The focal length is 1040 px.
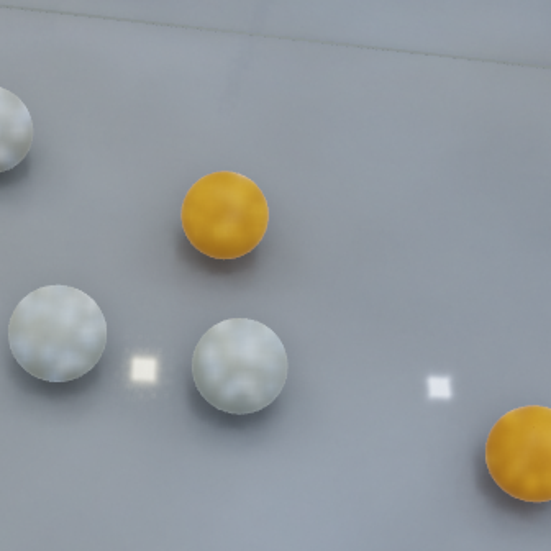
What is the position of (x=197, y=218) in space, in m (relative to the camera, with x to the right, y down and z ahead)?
(-0.035, -0.025, 0.470)

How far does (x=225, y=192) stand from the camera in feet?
1.538

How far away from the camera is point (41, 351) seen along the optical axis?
415mm

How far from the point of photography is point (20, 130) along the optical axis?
48.2cm

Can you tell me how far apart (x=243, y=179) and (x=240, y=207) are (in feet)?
0.053

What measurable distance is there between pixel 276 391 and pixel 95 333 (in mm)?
78

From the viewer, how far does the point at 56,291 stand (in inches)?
16.73

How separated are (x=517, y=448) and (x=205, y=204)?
0.560 feet

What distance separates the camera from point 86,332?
42.0cm

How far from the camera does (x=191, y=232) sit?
476 millimetres

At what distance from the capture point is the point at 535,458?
1.383 ft

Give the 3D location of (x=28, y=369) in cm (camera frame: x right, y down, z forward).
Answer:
(-10.1, 3.9, 42.4)

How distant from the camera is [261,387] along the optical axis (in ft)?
1.392
